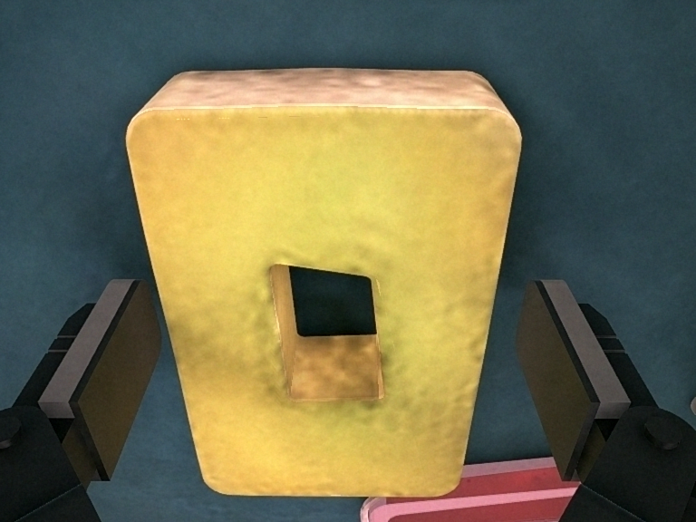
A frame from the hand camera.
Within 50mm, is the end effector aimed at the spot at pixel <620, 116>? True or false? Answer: False.
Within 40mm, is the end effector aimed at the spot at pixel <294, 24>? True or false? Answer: False.
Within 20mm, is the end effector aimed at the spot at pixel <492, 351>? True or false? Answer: False.
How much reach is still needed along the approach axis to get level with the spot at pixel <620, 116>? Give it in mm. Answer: 9mm.
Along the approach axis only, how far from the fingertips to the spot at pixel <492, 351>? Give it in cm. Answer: 0.9cm.
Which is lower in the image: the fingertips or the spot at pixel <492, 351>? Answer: The spot at pixel <492, 351>.
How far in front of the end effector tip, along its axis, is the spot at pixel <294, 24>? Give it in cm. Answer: 1.0cm.
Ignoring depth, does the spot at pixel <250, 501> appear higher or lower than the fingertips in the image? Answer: Lower.
